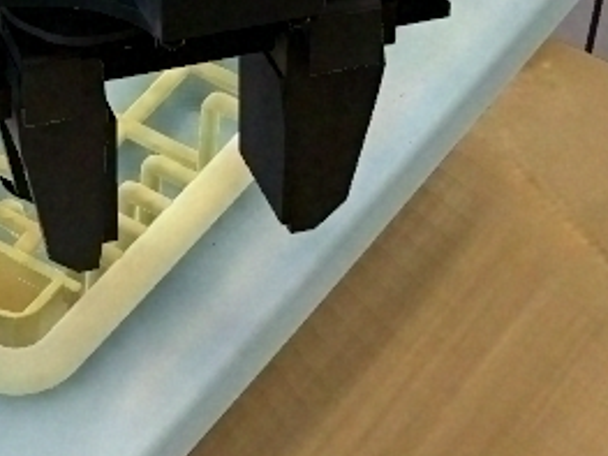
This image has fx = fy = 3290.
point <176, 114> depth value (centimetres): 73
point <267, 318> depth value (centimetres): 62
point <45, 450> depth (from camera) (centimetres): 60
